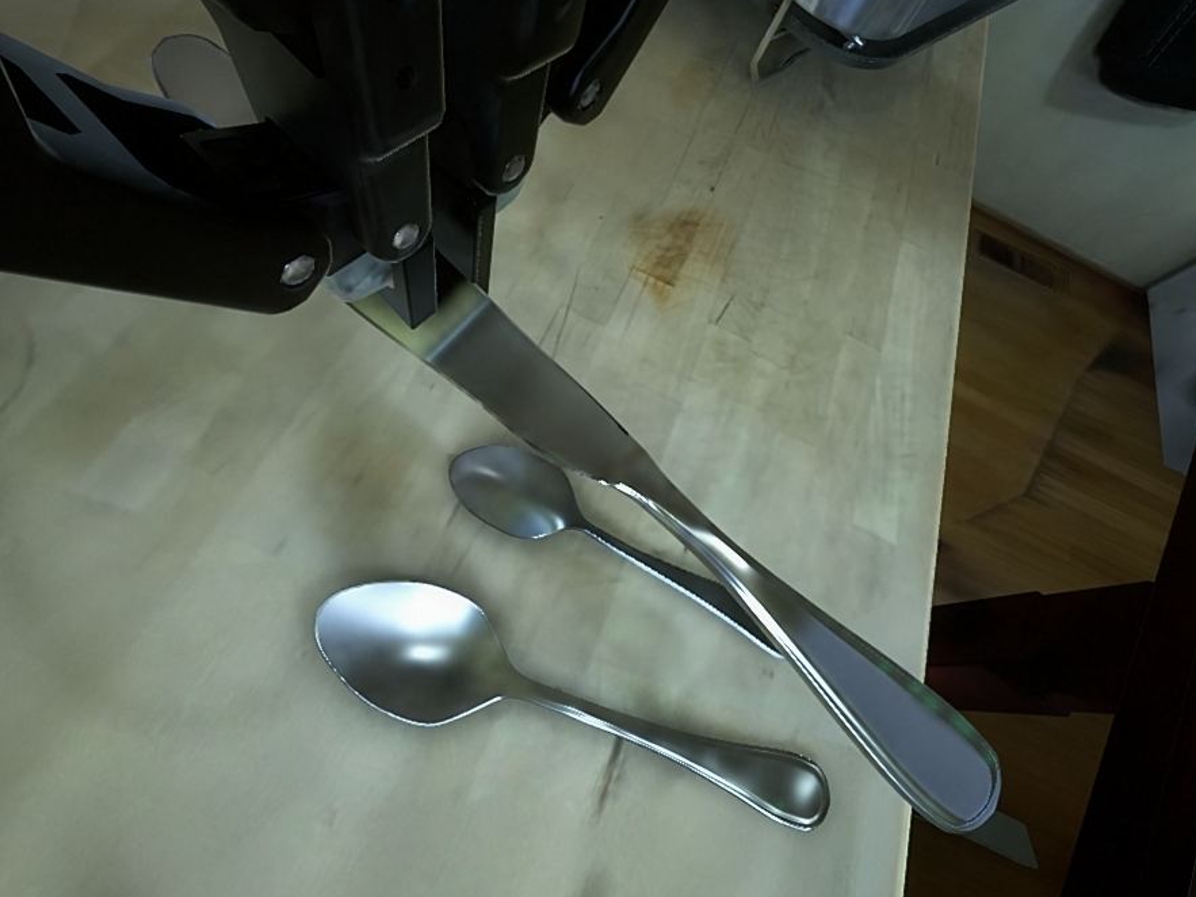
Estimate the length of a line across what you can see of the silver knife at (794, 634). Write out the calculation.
True span ≈ 16.7 cm
Edges: (434, 314), (993, 811)
Span in the image = √((993 − 434)² + (811 − 314)²) = 748 px
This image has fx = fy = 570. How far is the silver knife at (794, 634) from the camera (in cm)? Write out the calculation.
Distance from the camera = focal length × true span ÷ span in the image = 570 × 16.7 ÷ 748 = 12.7 cm
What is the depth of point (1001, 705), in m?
0.521
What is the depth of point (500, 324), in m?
0.123
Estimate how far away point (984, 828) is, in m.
1.122
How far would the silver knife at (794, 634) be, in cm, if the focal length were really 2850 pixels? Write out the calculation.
Distance from the camera = focal length × true span ÷ span in the image = 2850 × 16.7 ÷ 748 = 63.6 cm
